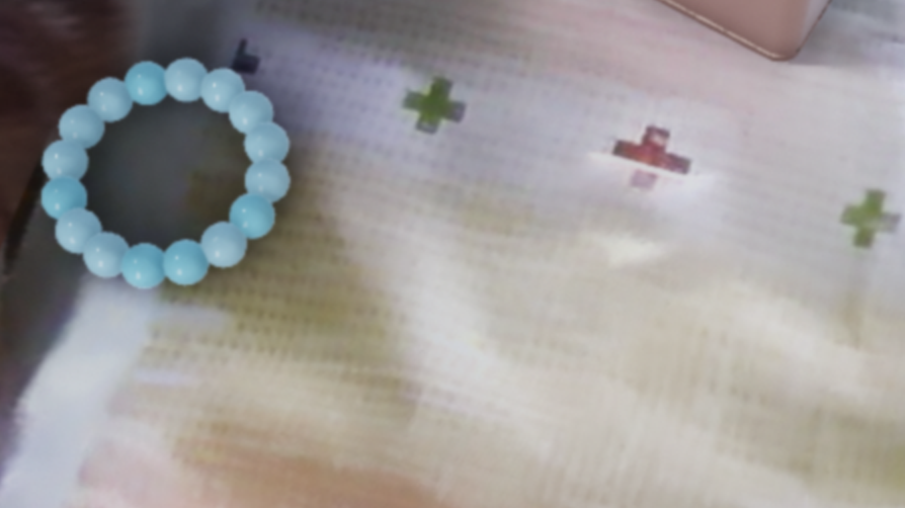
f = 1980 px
the light blue bead bracelet @ (72, 220) breadth = 6.5 cm
